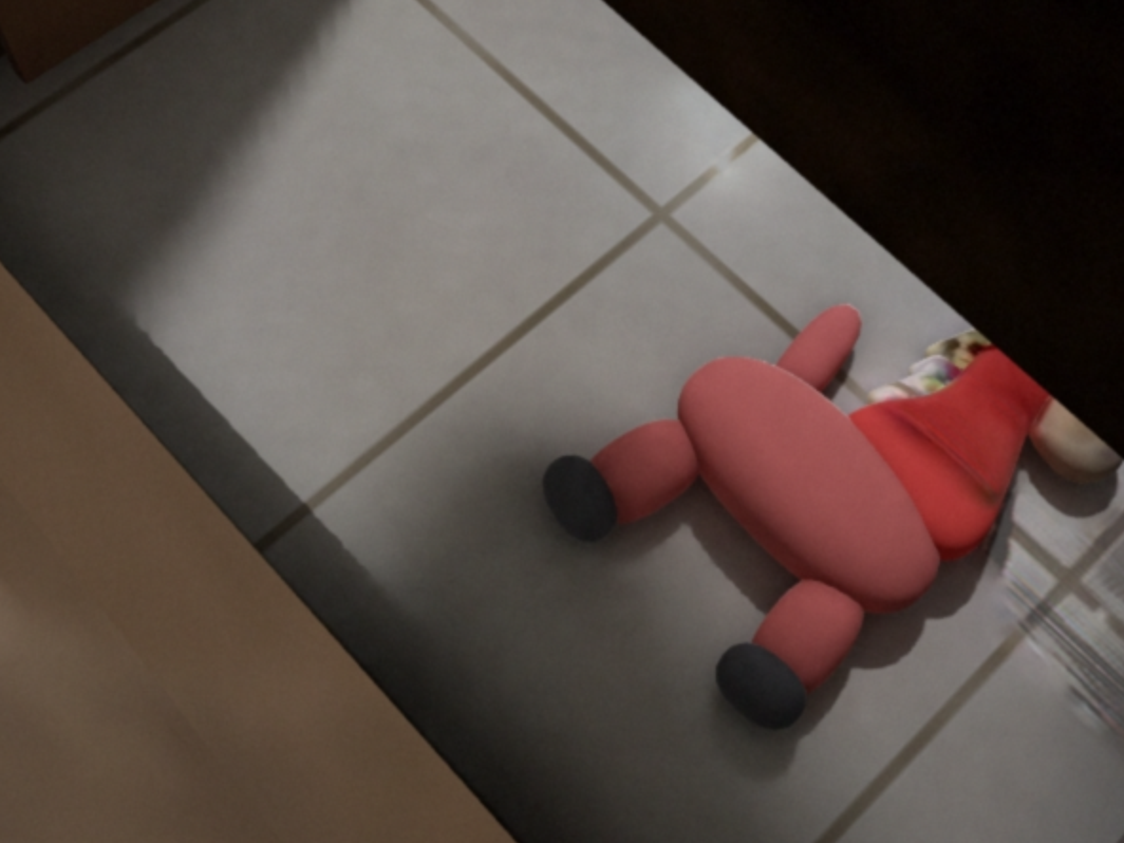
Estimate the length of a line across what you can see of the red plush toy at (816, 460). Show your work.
Actual size ≈ 18.8 cm
Edges: (735, 357), (921, 595)
Size in pixels = √((921 - 735)² + (595 - 357)²) = 302 px
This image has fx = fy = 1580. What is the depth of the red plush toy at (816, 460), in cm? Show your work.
Depth = focal length × actual size / size in pixels = 1580 × 18.8 / 302 = 98.4 cm
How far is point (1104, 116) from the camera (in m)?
0.393
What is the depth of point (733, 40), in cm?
50.3
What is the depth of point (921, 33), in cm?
42.8
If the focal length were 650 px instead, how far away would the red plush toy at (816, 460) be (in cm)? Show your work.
Depth = focal length × actual size / size in pixels = 650 × 18.8 / 302 = 40.5 cm
